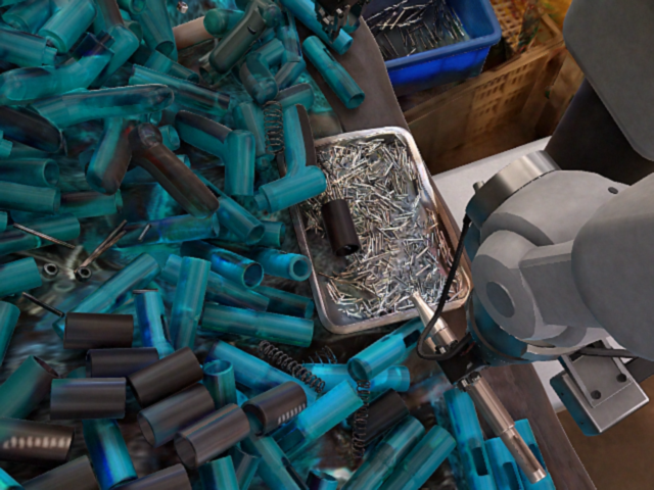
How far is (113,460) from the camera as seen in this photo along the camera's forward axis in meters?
0.54

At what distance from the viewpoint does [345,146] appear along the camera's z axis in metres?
0.83

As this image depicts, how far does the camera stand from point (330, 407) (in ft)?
2.03

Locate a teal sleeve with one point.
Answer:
(265, 330)

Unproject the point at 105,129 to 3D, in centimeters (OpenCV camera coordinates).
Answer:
(-24.3, -12.7, 71.6)

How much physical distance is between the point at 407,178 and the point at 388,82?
180 millimetres

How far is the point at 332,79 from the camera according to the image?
86.6 centimetres

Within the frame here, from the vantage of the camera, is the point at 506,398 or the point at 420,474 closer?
the point at 420,474

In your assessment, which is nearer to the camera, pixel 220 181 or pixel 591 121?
pixel 591 121

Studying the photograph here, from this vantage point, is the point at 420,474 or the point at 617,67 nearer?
the point at 617,67

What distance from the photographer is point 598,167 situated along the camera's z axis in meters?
0.73

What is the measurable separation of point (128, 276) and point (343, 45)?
440mm

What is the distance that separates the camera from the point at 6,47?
65.2 centimetres

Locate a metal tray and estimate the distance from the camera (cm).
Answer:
(444, 222), 77.6 cm

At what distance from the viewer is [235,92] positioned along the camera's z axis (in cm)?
87.6

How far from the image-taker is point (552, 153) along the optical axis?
0.80 m

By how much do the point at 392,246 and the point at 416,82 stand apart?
562 millimetres

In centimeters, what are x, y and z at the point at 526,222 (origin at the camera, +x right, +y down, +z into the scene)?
(10.3, -1.2, 33.5)

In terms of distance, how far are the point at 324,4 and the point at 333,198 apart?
222 millimetres
